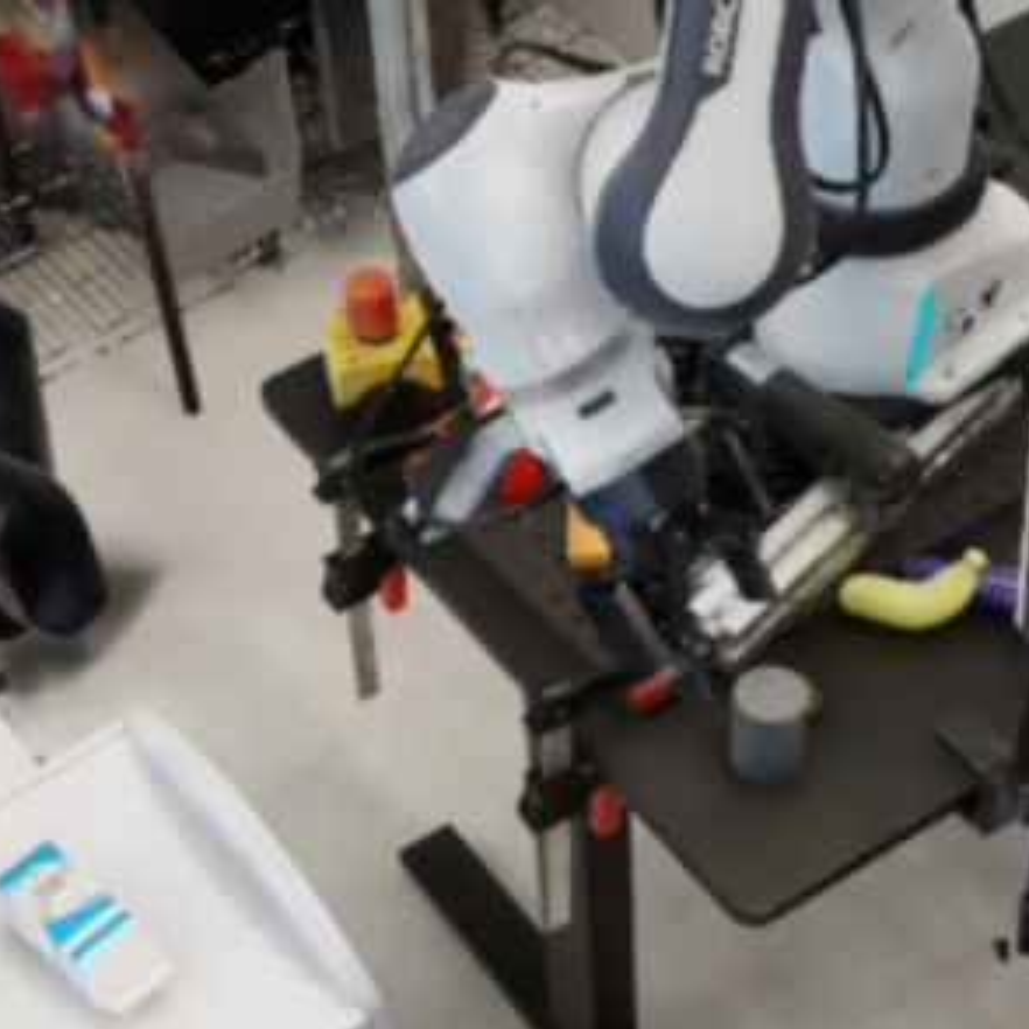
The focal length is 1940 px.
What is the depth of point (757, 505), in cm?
110.5
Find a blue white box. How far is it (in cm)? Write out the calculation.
Location: (68, 936)
Edge pixels: (49, 959), (111, 896)
Apparent size = √((111 - 49)² + (959 - 896)²) = 88 px
Actual size ≈ 4.7 cm
Distance = focal length · actual size / apparent size = 1940 · 4.7 / 88 = 103.6 cm
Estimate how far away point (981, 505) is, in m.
1.309
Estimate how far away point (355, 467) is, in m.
1.003
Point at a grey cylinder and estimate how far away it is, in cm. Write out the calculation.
Location: (785, 701)
Edge pixels: (770, 669), (770, 783)
Apparent size = 783 - 669 = 114 px
Actual size ≈ 7.1 cm
Distance = focal length · actual size / apparent size = 1940 · 7.1 / 114 = 120.8 cm
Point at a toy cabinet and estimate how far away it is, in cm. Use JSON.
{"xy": [208, 796], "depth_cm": 104.5}
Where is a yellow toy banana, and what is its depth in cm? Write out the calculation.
Location: (950, 600)
Edge pixels: (847, 612), (975, 582)
Apparent size = √((975 - 847)² + (612 - 582)²) = 131 px
Actual size ≈ 8.2 cm
Distance = focal length · actual size / apparent size = 1940 · 8.2 / 131 = 121.4 cm
